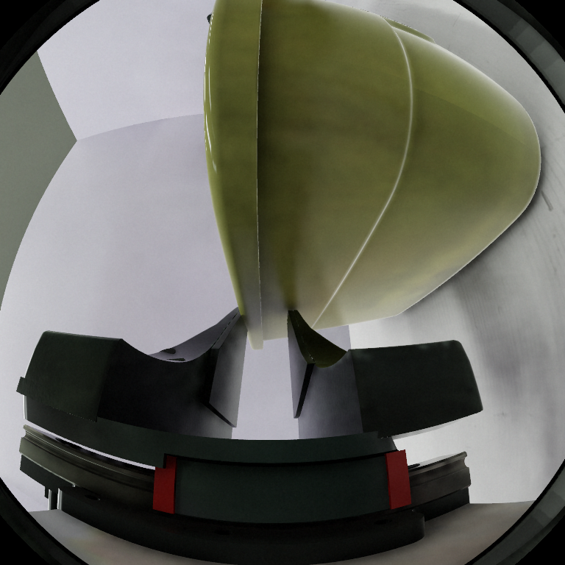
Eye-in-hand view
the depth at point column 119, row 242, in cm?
about 48.8 cm
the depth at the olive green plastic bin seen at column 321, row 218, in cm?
about 7.4 cm
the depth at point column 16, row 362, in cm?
about 34.7 cm
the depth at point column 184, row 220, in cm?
about 52.0 cm
